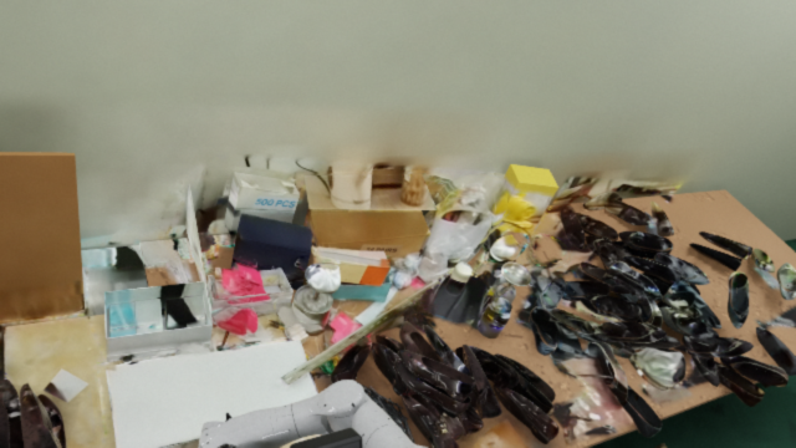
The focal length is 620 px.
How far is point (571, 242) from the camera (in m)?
2.966
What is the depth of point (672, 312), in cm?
260.2
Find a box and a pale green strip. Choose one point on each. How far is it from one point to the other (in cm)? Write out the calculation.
Box: pixel (113, 349), depth ≈ 179.5 cm
Pale green strip: pixel (367, 330), depth ≈ 215.2 cm
Offset across the image ≈ 71.8 cm
Depth offset = 215.2 - 179.5 = 35.7 cm
Distance = √(offset across the image² + depth offset²) = √(71.8² + 35.7²) = 80.2 cm
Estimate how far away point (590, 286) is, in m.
2.661
